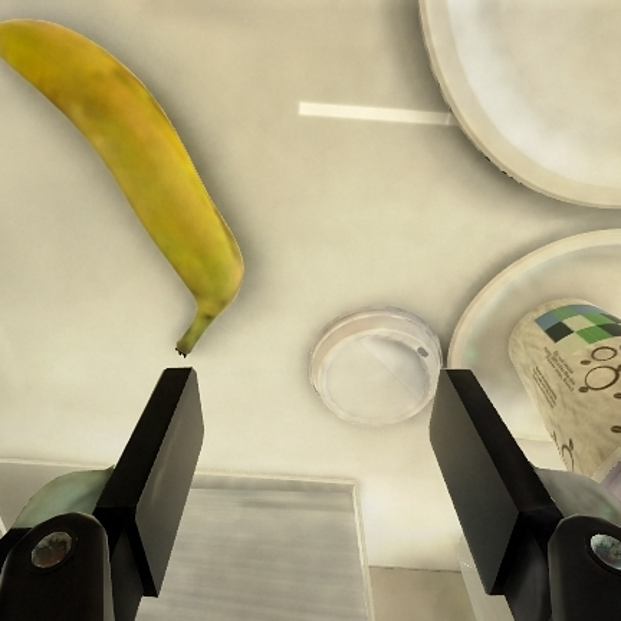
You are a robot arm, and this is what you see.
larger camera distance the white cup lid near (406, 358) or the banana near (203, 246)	the white cup lid
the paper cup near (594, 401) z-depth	17.8 centimetres
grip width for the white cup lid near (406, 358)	8.3 centimetres
